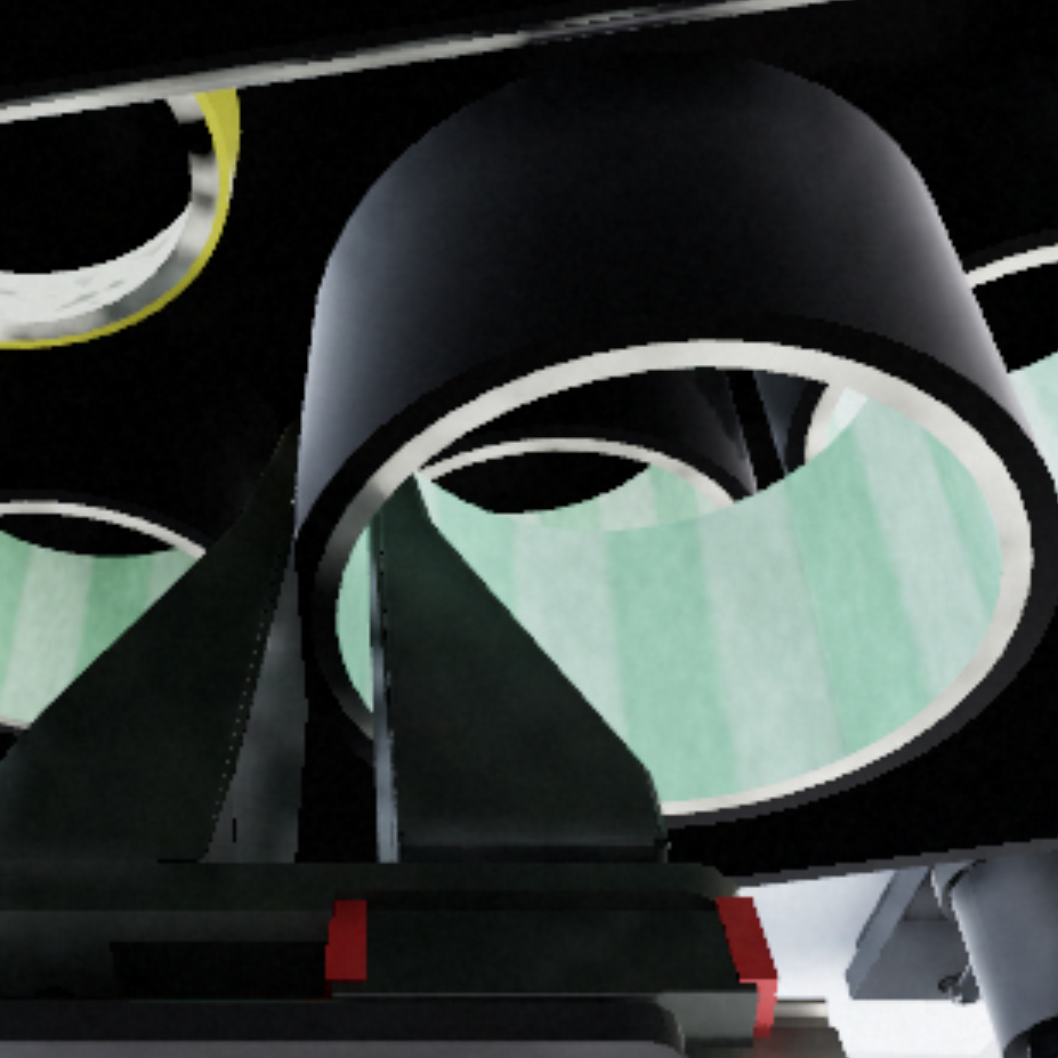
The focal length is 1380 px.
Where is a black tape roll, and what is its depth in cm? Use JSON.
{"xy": [508, 220], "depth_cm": 14.5}
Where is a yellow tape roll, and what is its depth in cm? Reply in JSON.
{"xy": [56, 303], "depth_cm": 26.9}
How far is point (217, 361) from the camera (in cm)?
29.1
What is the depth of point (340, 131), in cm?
25.3
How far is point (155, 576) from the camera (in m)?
0.33
